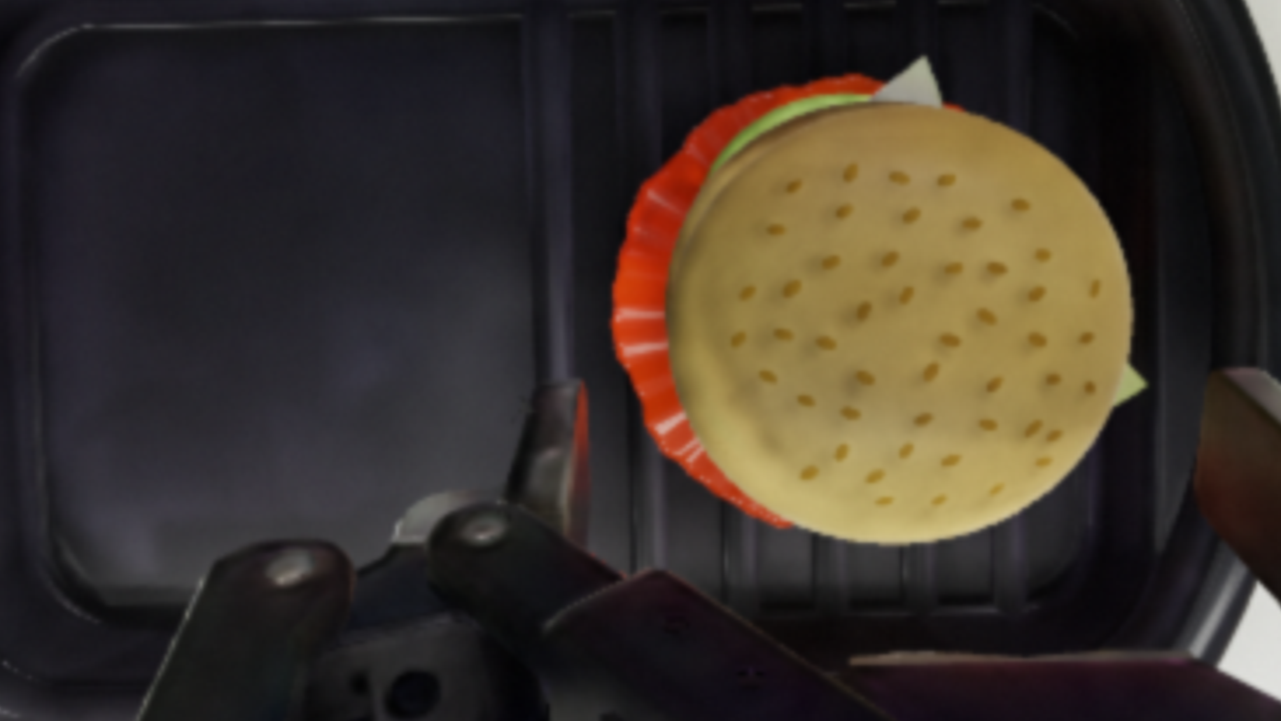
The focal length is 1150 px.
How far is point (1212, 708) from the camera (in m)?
0.093
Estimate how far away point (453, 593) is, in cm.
11.2
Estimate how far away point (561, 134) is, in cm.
21.7
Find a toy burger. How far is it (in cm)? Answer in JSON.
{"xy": [820, 239], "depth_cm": 15.5}
